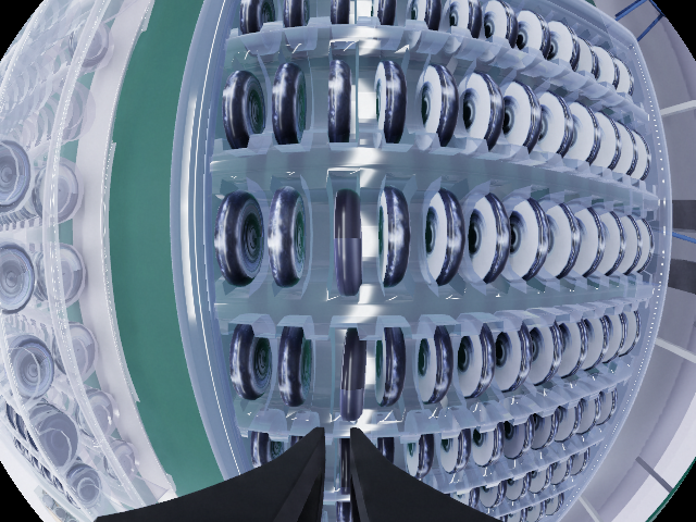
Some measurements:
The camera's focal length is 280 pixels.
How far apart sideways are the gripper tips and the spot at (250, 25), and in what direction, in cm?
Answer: 3.9 cm left
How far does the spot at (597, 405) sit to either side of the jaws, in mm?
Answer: 156 mm right
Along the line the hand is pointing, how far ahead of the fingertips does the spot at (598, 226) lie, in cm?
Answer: 1.1 cm
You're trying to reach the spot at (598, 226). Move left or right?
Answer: right
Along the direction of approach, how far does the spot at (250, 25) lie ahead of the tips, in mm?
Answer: 10 mm
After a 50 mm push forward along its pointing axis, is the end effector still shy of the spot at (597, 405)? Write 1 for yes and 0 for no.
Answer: 0
